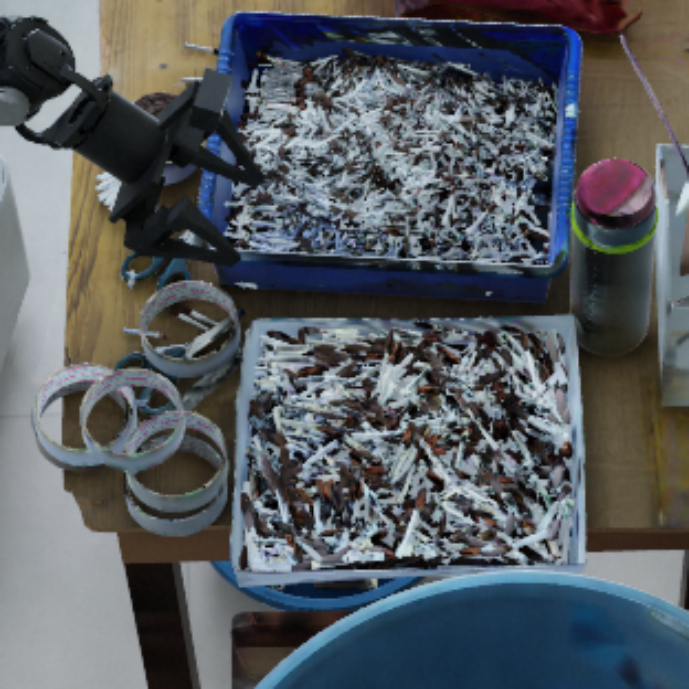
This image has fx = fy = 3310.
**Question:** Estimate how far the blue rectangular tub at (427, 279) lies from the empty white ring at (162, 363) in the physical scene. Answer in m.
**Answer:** 0.2 m

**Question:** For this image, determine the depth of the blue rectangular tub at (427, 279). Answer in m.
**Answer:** 2.8 m

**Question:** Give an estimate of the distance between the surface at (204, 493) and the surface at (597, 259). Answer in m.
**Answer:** 0.4 m

